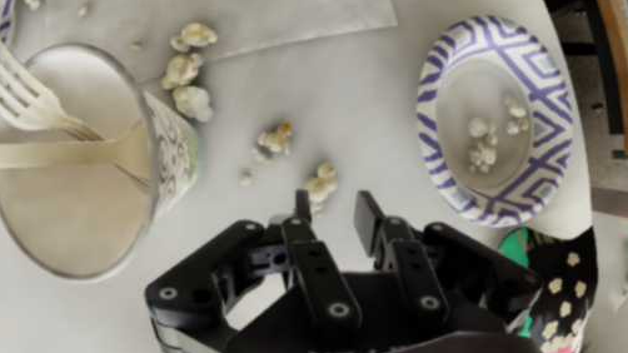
Q: How far ahead, along the approach direction, is the popcorn at pixel (x=320, y=192) from the gripper fingers?
A: 0.7 in
Q: What planar move lines the claw up with the spot at pixel (x=487, y=127), no forward motion?
A: 4.7 in right / 1.7 in up
Q: In the gripper's camera frame: up or down to point at the spot at pixel (x=219, y=114)?
A: up
